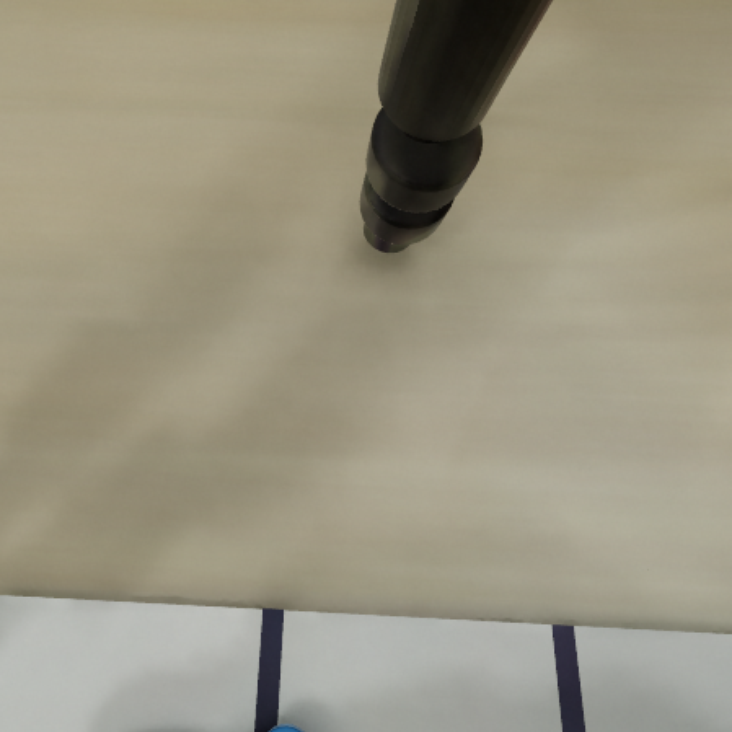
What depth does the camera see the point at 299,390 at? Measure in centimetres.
~17.1 centimeters
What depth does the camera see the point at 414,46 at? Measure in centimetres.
~10.7 centimeters
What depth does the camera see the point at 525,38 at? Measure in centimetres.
~10.4 centimeters
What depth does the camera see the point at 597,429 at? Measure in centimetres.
~17.3 centimeters
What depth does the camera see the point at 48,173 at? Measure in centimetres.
~19.0 centimeters
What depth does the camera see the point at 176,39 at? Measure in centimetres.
~21.4 centimeters
